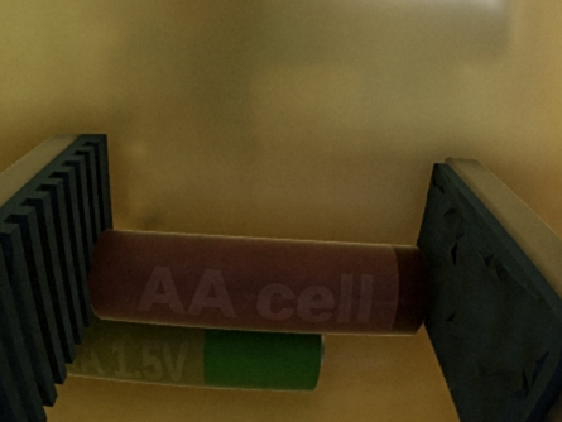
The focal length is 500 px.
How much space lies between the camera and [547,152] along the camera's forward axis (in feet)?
0.24

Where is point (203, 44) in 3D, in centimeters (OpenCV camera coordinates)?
(-1.1, -2.3, 6.6)

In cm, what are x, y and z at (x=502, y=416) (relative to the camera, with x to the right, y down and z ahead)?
(2.3, 2.1, 4.4)

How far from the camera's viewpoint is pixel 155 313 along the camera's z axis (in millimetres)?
69

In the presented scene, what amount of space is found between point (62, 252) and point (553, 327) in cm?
5.4

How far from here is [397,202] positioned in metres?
0.08

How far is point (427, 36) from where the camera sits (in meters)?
0.07

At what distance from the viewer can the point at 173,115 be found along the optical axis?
0.07 meters

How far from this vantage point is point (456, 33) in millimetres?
66

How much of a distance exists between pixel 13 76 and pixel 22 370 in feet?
0.15

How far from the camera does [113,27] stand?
6.5cm

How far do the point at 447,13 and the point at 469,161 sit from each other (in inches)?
0.89

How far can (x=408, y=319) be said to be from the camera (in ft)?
0.23
